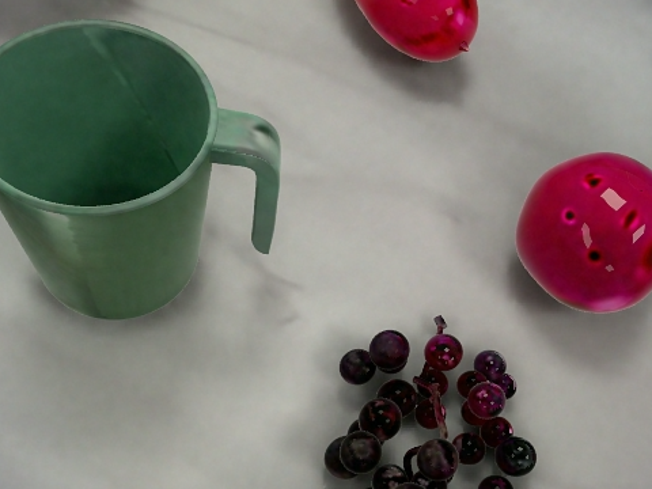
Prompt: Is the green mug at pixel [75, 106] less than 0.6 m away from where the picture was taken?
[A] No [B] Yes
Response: [B] Yes

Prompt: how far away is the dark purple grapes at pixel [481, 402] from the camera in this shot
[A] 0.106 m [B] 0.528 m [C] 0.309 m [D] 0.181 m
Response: [C] 0.309 m

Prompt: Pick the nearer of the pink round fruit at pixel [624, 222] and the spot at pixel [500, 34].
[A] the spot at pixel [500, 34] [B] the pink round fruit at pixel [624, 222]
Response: [B] the pink round fruit at pixel [624, 222]

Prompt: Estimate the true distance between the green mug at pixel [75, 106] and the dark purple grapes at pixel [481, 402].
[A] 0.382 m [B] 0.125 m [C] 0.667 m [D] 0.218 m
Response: [D] 0.218 m

